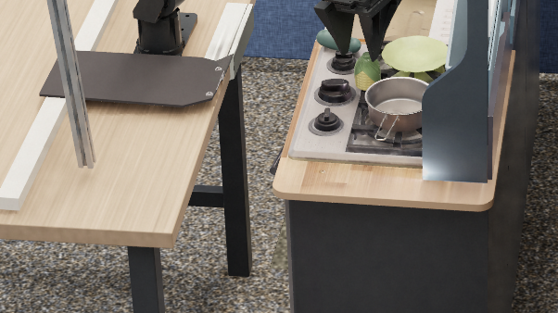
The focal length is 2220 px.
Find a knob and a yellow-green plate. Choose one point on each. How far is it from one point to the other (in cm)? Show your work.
Knob: at (337, 94), depth ≈ 306.3 cm
Yellow-green plate: at (427, 49), depth ≈ 314.0 cm
Offset across the image ≈ 14.0 cm
Depth offset = 314.0 - 306.3 = 7.7 cm
Total distance = √(offset across the image² + depth offset²) = √(14.0² + 7.7²) = 16.0 cm
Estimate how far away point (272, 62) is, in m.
4.208
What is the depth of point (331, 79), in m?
3.081
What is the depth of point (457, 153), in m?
2.893
